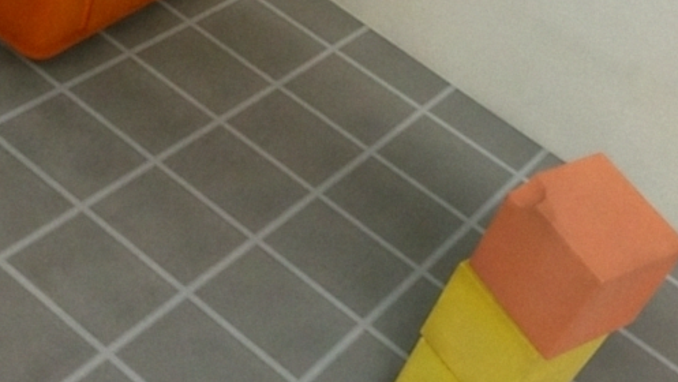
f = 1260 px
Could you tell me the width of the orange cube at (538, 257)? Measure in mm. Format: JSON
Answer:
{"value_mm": 49}
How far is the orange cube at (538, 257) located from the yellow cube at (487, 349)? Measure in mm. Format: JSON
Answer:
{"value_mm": 38}
